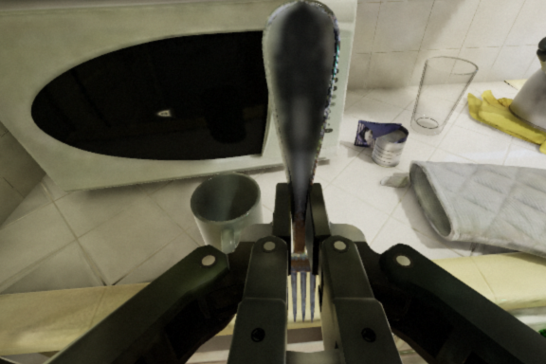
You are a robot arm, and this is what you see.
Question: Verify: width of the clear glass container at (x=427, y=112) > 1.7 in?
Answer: yes

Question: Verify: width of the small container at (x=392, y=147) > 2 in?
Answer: yes

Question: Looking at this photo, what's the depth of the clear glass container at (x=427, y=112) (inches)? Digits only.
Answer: 20.1

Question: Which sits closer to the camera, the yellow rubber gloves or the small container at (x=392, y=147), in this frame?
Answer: small container

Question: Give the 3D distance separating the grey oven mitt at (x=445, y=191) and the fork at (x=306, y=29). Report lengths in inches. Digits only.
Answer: 14.2

